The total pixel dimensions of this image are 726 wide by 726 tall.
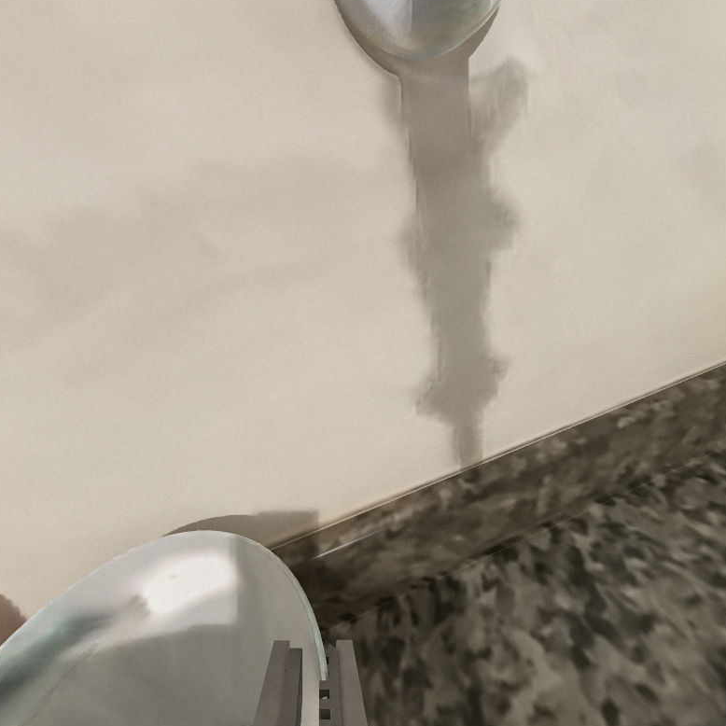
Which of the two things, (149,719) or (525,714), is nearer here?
(149,719)

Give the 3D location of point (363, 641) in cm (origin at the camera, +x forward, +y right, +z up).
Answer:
(15.4, -0.3, -14.1)

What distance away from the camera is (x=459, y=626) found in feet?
0.518

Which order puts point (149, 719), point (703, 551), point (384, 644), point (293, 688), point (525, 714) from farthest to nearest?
1. point (703, 551)
2. point (384, 644)
3. point (525, 714)
4. point (149, 719)
5. point (293, 688)

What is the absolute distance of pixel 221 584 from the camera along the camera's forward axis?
0.316ft

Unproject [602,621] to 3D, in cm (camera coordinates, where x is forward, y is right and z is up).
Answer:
(15.8, 10.4, -12.1)

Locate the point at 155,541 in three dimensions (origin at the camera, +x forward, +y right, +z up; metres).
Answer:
(0.090, -0.066, -0.057)

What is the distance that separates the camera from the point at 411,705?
0.431ft

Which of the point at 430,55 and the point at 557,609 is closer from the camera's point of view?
the point at 430,55

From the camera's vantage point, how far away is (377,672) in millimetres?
142

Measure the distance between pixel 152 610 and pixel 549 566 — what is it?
0.620 ft

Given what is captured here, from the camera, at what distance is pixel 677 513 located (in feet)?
0.673

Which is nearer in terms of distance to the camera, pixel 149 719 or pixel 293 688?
pixel 293 688

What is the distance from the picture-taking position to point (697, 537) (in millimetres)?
191

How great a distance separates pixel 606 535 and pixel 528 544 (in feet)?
0.132

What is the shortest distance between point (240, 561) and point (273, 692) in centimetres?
4.2

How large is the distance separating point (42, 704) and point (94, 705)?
0.016 m

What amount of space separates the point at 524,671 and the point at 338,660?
0.127 m

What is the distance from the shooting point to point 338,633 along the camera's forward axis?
0.518ft

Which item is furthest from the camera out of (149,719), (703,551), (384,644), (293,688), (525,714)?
(703,551)

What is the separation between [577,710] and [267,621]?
0.423 ft

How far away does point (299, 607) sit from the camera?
0.075 metres

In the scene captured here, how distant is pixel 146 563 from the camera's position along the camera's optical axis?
90 mm
